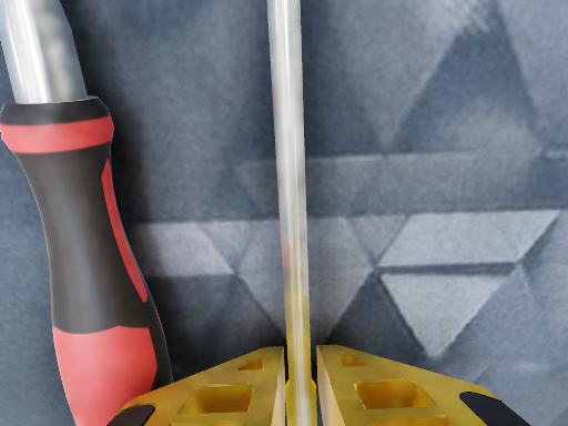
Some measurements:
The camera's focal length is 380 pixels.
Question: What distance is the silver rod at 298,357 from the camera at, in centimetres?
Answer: It's about 8 cm away.

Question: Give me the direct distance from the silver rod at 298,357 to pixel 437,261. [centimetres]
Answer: Around 4 cm.

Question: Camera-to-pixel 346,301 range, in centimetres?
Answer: Looks like 8 cm.

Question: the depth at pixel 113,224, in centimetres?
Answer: Close to 7 cm.

